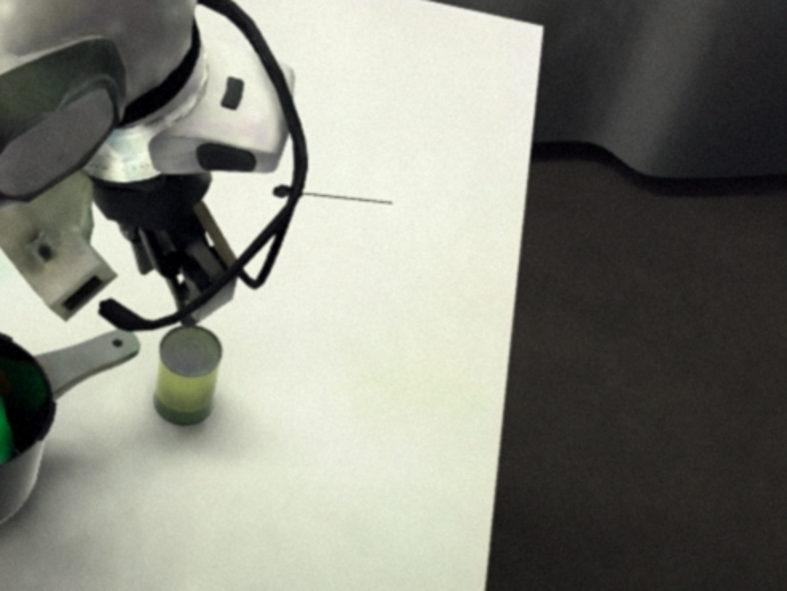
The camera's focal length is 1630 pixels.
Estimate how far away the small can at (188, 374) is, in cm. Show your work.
Real size ~ 4.1 cm
Edges: (156, 371), (217, 378)
Size in pixels = sqrt((217 - 156)**2 + (378 - 371)**2) = 61 px
Distance from the camera = focal length * real size / size in pixels = 1630 * 4.1 / 61 = 109.6 cm
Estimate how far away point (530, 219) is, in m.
2.39
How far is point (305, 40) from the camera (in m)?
1.44
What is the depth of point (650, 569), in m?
2.02
